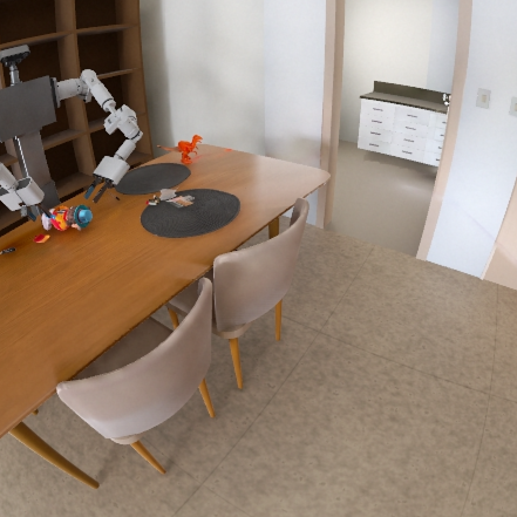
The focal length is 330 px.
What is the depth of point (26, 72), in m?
1.787
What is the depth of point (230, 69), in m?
2.399
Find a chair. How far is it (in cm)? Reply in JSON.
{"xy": [128, 403], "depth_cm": 64.7}
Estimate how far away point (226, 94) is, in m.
2.530
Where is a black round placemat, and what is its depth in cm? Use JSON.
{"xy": [191, 217], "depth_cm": 118.5}
